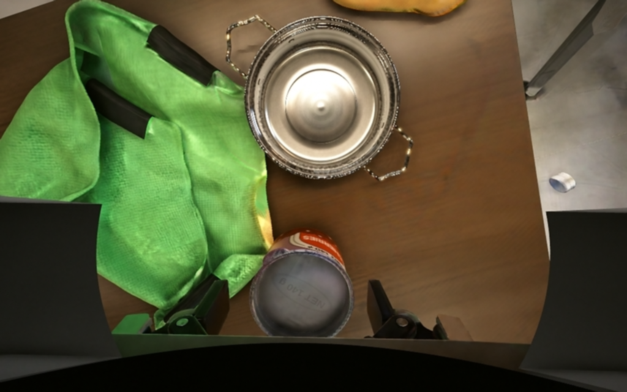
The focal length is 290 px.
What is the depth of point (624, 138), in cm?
89.9
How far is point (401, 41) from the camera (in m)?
0.20
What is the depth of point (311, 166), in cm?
21.5
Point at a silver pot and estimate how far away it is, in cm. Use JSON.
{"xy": [317, 99], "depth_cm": 21.0}
